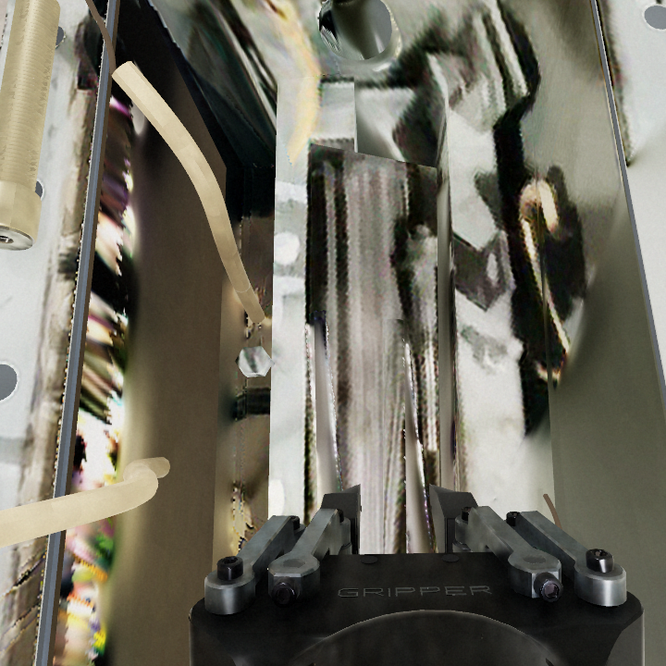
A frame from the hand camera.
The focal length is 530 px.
the brass stud at (27, 67) depth from viewpoint: 235 mm
point (89, 19)/point (511, 569) farther from lens: point (89, 19)
measured depth of point (524, 659): 75 mm
estimated 3D distance, the brass stud at (27, 67) to point (524, 659): 274 mm
point (48, 351) distance to camera: 220 mm
dist point (18, 151) to point (511, 569): 233 mm
point (18, 151) distance from lens: 223 mm
distance from camera to point (27, 86): 233 mm
